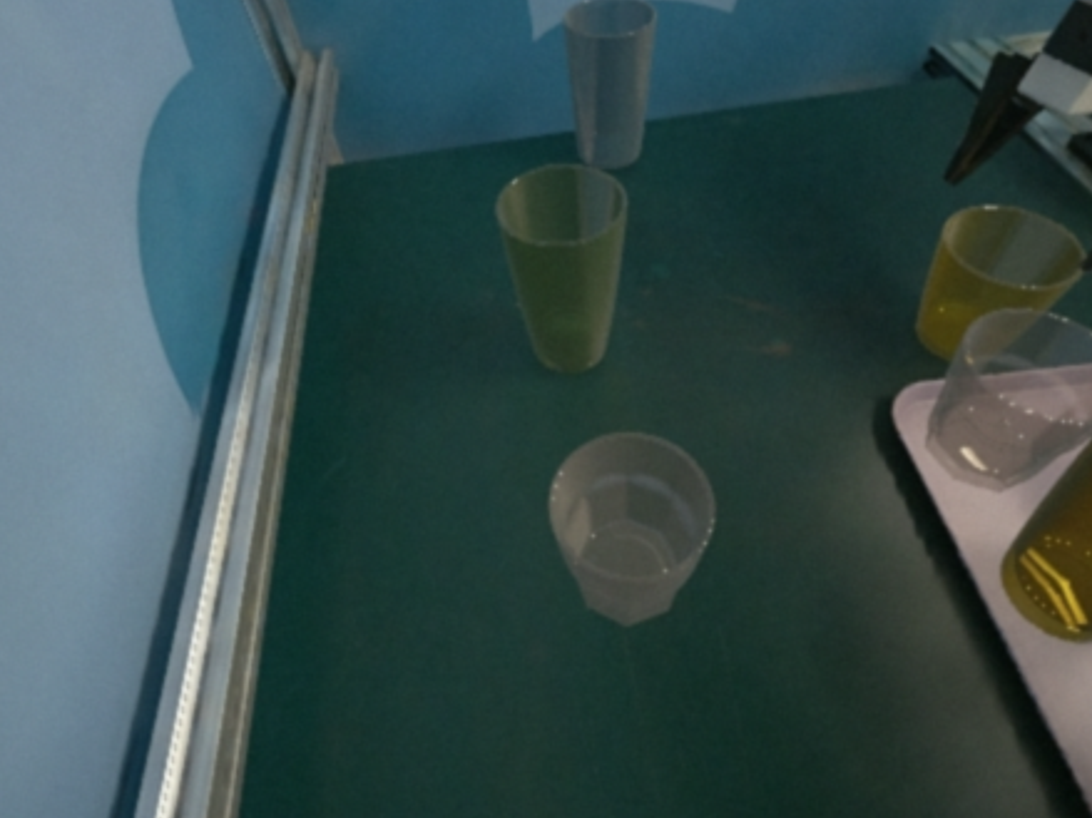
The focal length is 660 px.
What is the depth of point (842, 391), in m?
0.480
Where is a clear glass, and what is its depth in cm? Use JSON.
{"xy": [998, 438], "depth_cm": 37.5}
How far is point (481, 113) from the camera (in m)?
0.775
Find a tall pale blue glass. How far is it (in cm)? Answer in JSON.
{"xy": [605, 120], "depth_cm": 62.7}
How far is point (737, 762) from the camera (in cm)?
33.8
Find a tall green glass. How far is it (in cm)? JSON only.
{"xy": [578, 282], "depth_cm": 41.9}
